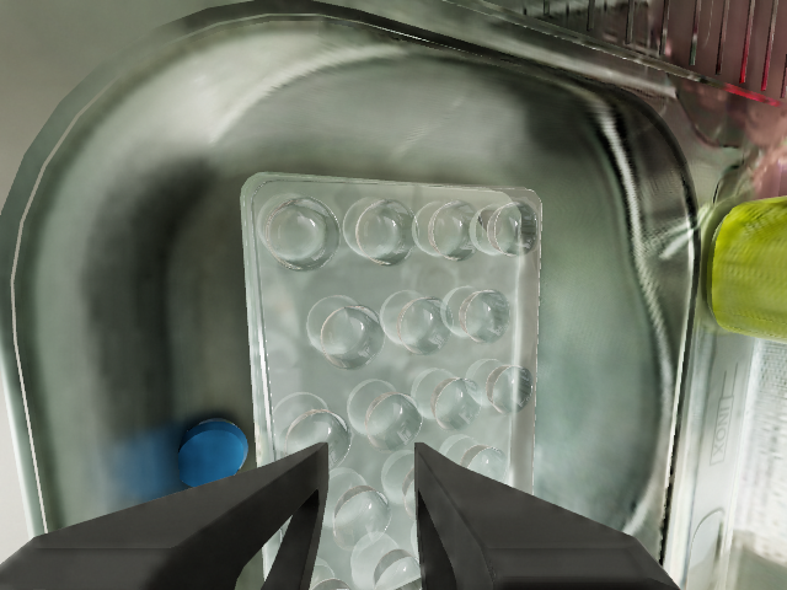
[INFO] end effector to the blue cap near [198, 460] axial: 11.2 cm.
[INFO] axial distance tip to the surface at [710, 277]: 12.8 cm.
[INFO] sideways and up-down fingertip shift to the surface at [726, 253]: Right 21.1 cm and up 6.2 cm.
